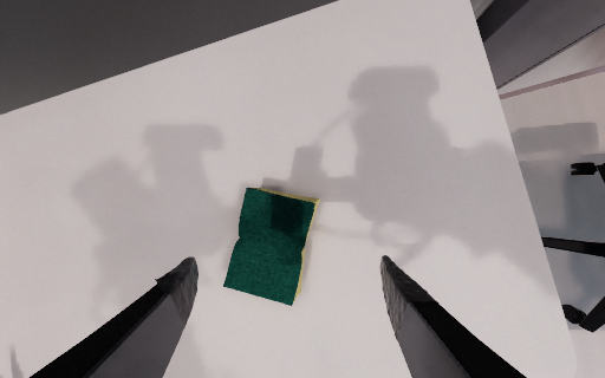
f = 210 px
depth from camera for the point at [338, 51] Roughly 9.0 inches.
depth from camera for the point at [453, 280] Roughly 8.4 inches.
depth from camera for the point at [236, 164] Roughly 9.3 inches.
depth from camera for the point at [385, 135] Roughly 8.7 inches.
